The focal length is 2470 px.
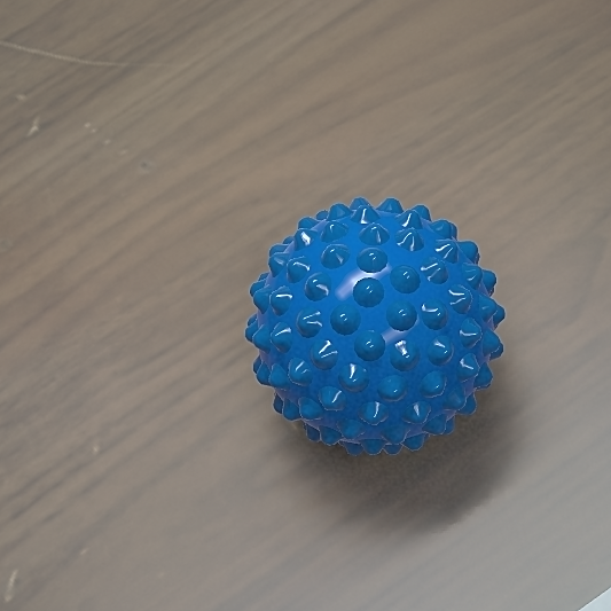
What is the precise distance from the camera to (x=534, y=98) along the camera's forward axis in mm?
685

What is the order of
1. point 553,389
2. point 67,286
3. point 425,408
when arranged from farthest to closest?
1. point 67,286
2. point 553,389
3. point 425,408

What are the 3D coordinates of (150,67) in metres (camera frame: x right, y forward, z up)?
(-0.045, 0.714, 0.069)

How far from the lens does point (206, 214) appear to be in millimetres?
683

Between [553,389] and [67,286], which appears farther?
[67,286]

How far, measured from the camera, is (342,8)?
0.713 meters

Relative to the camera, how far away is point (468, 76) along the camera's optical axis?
0.693m

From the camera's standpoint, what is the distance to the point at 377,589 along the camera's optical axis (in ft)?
2.017

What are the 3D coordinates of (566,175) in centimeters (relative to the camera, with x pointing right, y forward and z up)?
(7.1, 67.0, 3.5)

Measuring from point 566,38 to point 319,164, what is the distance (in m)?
0.079

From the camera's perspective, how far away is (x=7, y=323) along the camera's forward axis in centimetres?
67.5

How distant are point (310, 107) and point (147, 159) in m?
0.048

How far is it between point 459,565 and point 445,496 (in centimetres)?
2.0

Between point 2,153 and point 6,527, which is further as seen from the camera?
point 2,153

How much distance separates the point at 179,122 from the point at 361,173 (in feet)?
0.188

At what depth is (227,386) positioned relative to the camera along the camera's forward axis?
653 mm

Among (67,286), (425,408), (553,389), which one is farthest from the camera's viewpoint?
(67,286)

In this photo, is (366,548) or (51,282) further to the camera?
(51,282)

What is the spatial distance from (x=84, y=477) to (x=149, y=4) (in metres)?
0.157

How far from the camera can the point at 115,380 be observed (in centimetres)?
66.0

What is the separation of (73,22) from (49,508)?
0.161 meters

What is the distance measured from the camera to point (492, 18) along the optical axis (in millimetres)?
702

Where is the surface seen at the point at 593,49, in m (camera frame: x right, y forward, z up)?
(0.080, 0.691, 0.071)
